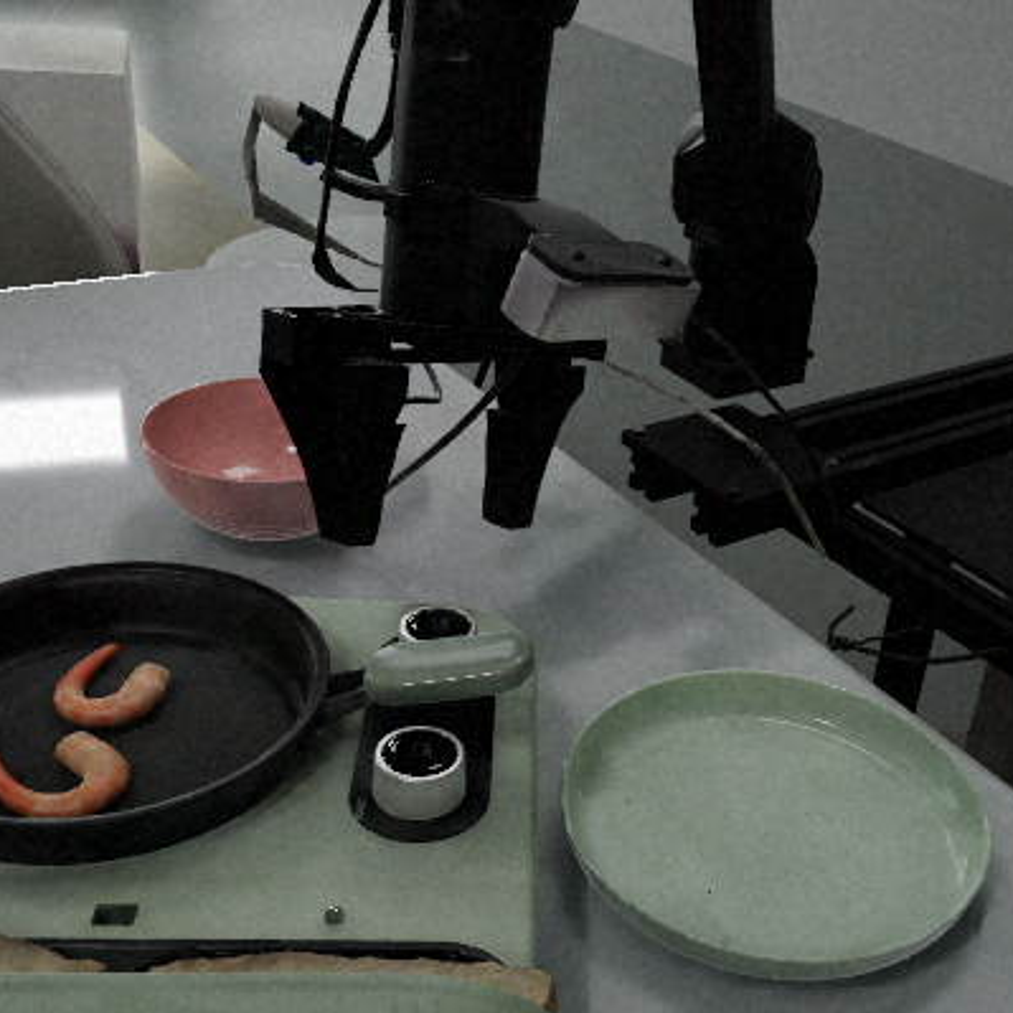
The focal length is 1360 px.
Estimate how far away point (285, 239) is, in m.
1.645
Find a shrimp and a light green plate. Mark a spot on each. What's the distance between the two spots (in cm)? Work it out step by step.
Shrimp: at (107, 709), depth ≈ 51.8 cm
Light green plate: at (658, 821), depth ≈ 57.7 cm
Gap in the image plane ≈ 21.6 cm
Depth gap = 57.7 - 51.8 = 5.9 cm
Distance = √(gap in the image plane² + depth gap²) = √(21.6² + 5.9²) = 22.4 cm
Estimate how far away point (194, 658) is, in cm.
56.7
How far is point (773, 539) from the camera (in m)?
2.407
